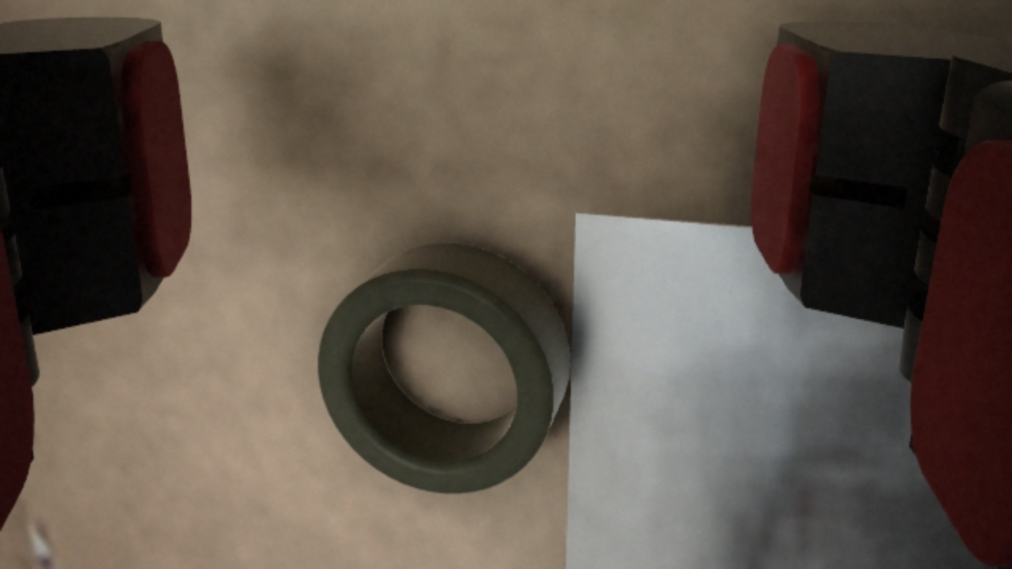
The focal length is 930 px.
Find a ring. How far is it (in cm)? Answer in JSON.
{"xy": [430, 278], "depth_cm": 19.2}
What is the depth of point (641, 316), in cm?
20.5
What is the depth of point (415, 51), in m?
0.200
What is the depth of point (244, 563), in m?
0.265
